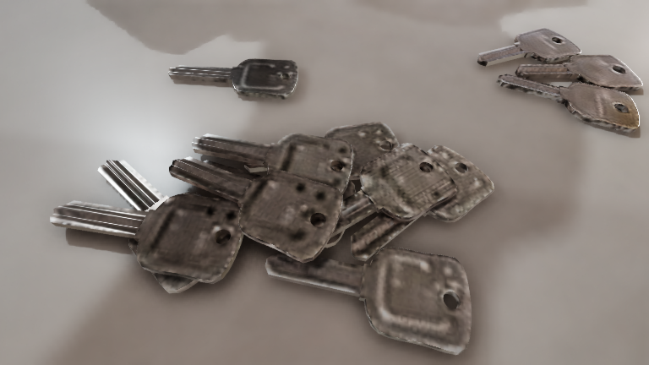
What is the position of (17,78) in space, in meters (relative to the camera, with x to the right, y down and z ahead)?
(-0.109, -0.037, 0.112)

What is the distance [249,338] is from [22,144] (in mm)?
91

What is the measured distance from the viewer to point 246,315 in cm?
6.8

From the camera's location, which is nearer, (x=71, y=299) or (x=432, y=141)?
(x=71, y=299)

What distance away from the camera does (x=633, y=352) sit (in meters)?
0.067

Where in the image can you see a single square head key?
(242,75)

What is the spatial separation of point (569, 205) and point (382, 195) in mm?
54

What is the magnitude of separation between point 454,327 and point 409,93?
0.261 ft

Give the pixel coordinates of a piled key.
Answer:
(190, 224)

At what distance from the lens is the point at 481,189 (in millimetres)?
87

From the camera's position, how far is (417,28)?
14.2 centimetres

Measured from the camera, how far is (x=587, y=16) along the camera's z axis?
154mm

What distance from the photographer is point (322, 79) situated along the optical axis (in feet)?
0.386

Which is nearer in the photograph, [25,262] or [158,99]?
[25,262]

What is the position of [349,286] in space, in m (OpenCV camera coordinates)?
(0.006, 0.023, 0.070)

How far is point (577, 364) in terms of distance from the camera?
65 millimetres

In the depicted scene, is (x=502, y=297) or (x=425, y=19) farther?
(x=425, y=19)

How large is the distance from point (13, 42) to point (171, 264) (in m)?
0.128

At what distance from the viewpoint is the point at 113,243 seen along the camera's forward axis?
77 millimetres
